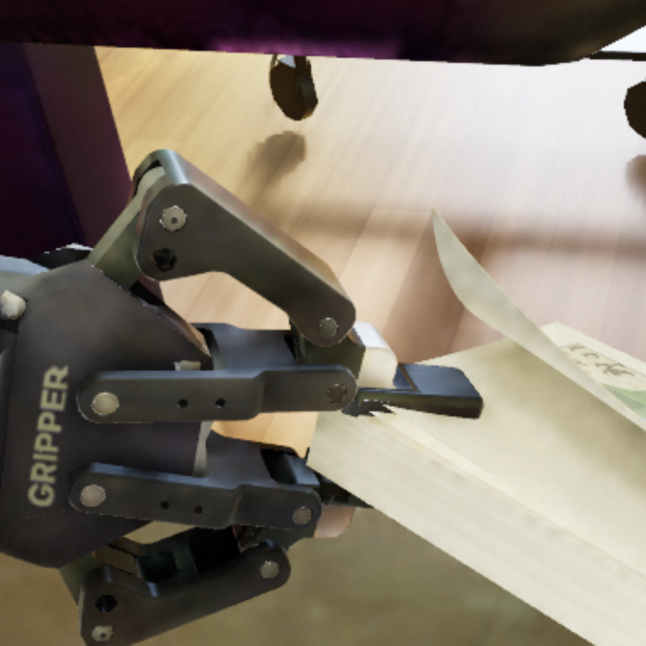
Question: What distance is there between the spot at pixel (213, 60) and the spot at pixel (332, 131)?
A. 34 cm
B. 139 cm
C. 282 cm
D. 69 cm
Answer: A

Question: Let me know the depth of the spot at pixel (311, 334).
A. 48 cm
B. 28 cm
Answer: B

Question: Looking at this photo, is the spot at pixel (213, 60) or the spot at pixel (330, 143) farther from where the picture was taken?
A. the spot at pixel (330, 143)
B. the spot at pixel (213, 60)
Answer: B

Question: please estimate depth for the spot at pixel (412, 412)
A. 30 cm
B. 15 cm
Answer: A

Question: How far back from the lens is the spot at pixel (136, 128)?
A. 181 cm
B. 436 cm
C. 281 cm
D. 676 cm
Answer: A

Question: How far from the spot at pixel (311, 334) is the spot at pixel (136, 128)?
A. 299 cm
B. 159 cm
C. 561 cm
Answer: B

